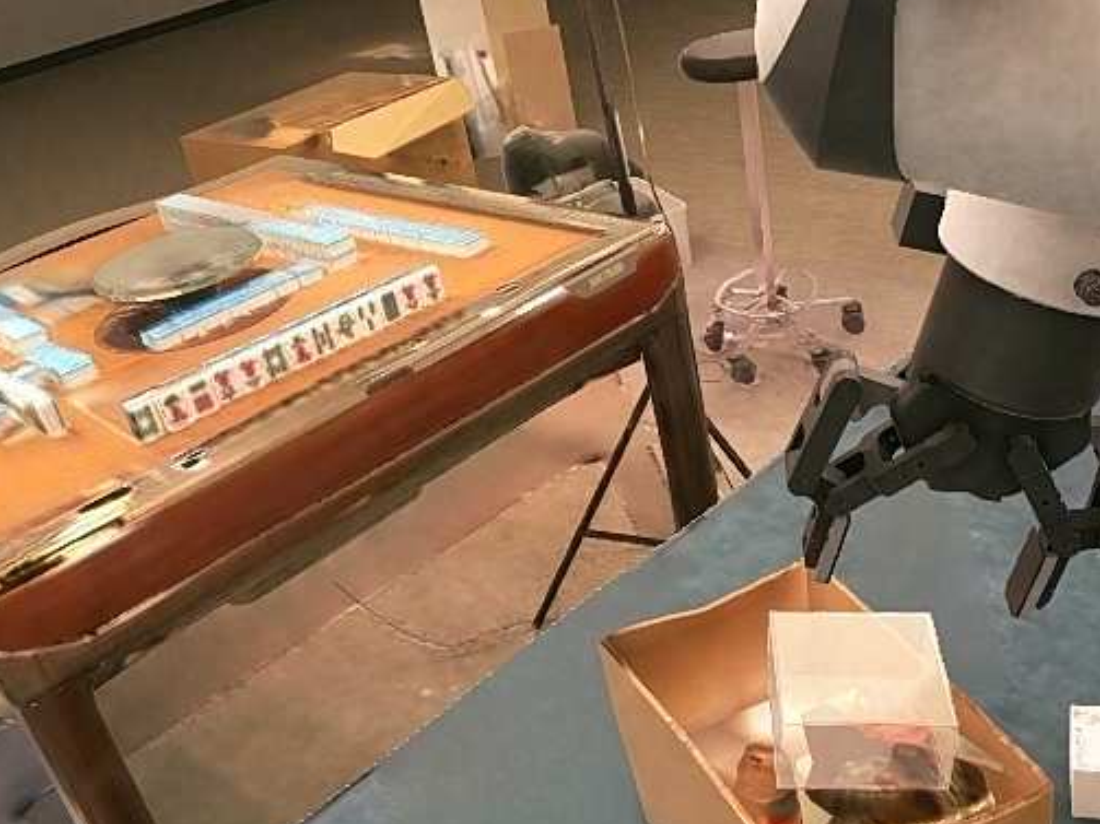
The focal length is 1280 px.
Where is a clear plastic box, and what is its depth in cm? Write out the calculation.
Location: (829, 728)
Edges: (770, 701), (953, 701)
Apparent span = 953 - 770 = 183 px
Real span ≈ 8.7 cm
Distance = focal length · real span / apparent span = 1280 · 8.7 / 183 = 60.9 cm
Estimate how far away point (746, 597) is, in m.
0.751
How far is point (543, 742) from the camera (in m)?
0.891
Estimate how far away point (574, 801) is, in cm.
83.9
